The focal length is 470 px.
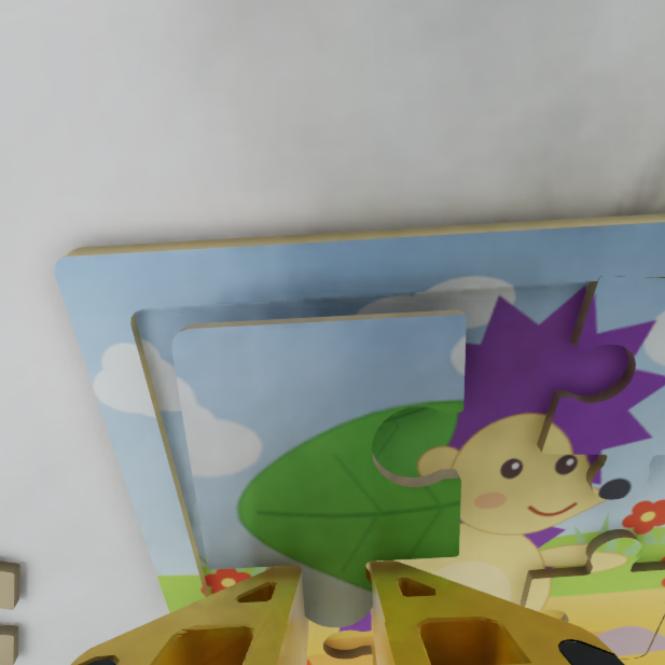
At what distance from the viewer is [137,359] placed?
0.292 ft

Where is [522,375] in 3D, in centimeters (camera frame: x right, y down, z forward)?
(4.0, 0.9, 9.8)

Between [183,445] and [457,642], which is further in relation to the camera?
[183,445]

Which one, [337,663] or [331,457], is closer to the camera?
[331,457]

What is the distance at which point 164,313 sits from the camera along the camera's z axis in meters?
0.09

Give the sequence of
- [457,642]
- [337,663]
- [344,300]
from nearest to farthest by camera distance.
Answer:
[457,642] < [344,300] < [337,663]

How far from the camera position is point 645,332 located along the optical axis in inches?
3.59

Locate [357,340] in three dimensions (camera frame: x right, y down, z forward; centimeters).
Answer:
(0.4, 0.1, 6.7)

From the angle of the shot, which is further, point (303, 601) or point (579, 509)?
point (579, 509)

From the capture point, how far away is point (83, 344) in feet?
0.28

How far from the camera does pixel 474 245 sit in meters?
0.08

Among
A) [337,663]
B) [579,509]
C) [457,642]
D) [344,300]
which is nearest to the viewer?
[457,642]

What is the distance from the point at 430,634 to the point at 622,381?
6.6 cm

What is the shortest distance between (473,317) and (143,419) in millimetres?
69

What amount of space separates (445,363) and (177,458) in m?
0.07

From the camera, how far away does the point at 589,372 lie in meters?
0.10

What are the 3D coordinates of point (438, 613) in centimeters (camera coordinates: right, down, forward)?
(1.4, 3.8, 6.4)

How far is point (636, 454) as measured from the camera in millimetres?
106

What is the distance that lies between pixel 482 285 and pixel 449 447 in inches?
1.60

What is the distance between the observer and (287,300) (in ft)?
0.29

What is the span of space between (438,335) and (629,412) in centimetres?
6.1

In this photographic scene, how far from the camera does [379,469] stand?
0.246ft
